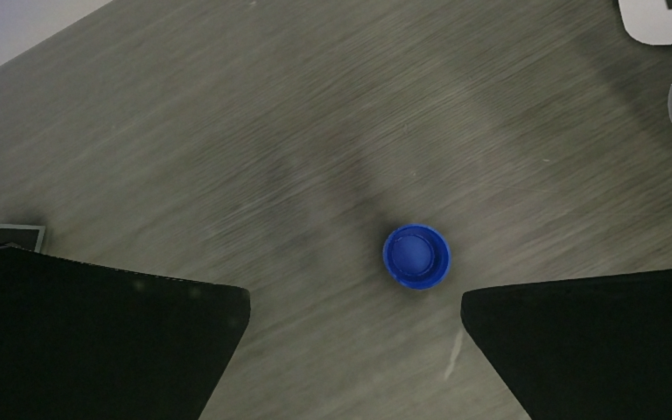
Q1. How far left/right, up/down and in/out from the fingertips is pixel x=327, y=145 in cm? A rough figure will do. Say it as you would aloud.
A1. Left by one centimetre; up by five centimetres; forward by seven centimetres.

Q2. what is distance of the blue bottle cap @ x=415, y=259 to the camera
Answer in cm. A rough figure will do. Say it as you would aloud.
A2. Eleven centimetres.

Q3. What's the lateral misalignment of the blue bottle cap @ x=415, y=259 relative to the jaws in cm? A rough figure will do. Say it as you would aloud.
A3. Right by three centimetres.

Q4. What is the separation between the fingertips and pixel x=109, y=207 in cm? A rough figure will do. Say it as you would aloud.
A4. Seventeen centimetres.

